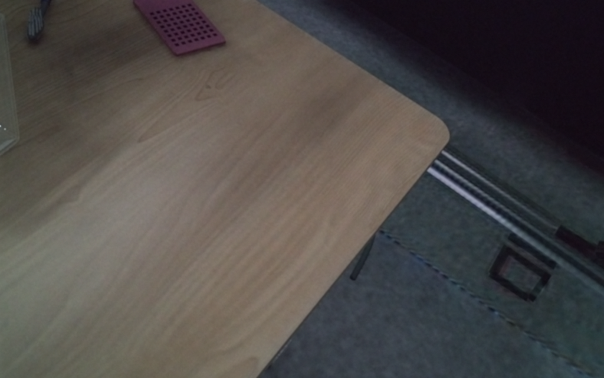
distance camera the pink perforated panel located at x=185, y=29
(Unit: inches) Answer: Approximately 22.9 inches.
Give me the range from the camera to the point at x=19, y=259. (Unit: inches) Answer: About 16.0 inches from the camera.
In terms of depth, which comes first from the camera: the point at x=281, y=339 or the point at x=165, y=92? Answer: The nearer one is the point at x=281, y=339.
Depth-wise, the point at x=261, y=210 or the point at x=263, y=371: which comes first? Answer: The closer one is the point at x=263, y=371.
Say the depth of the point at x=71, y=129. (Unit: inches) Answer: The depth is 19.0 inches.
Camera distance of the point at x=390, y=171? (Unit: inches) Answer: Maybe 21.1 inches.
